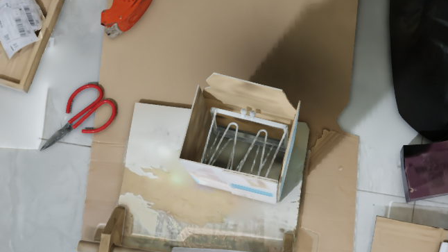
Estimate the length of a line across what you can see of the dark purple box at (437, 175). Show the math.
Physical size: about 11.7 cm
Opposite edges: (433, 143), (440, 196)
Size in pixels = sqrt((440 - 433)^2 + (196 - 143)^2) = 53 px
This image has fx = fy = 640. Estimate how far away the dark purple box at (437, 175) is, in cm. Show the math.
Distance from the camera = focal length * physical size / size in pixels = 640 * 11.7 / 53 = 141.3 cm
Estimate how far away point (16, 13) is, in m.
1.479
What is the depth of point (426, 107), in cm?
146.0
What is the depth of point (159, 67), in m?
1.502
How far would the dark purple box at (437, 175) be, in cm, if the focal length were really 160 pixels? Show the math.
Distance from the camera = focal length * physical size / size in pixels = 160 * 11.7 / 53 = 35.3 cm
